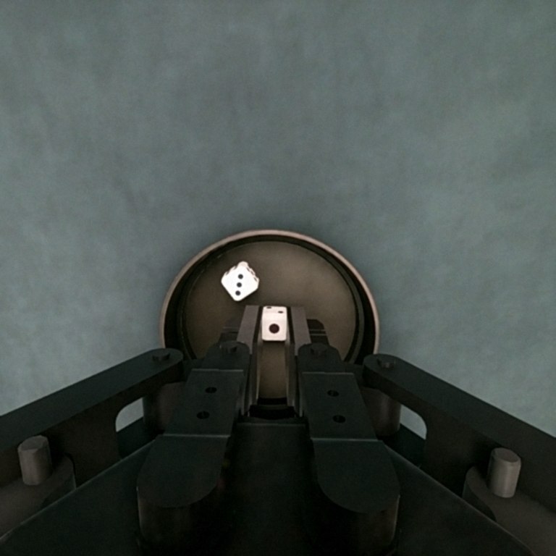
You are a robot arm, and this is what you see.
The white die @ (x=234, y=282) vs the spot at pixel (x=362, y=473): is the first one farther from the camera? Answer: yes
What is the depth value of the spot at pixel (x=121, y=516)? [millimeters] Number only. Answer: 62
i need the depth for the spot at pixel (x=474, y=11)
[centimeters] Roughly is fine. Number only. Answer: 14
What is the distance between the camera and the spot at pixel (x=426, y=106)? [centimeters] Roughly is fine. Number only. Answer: 15
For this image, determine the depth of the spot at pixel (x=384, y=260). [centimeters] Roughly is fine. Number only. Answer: 16
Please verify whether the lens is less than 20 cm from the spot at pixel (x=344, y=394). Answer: yes
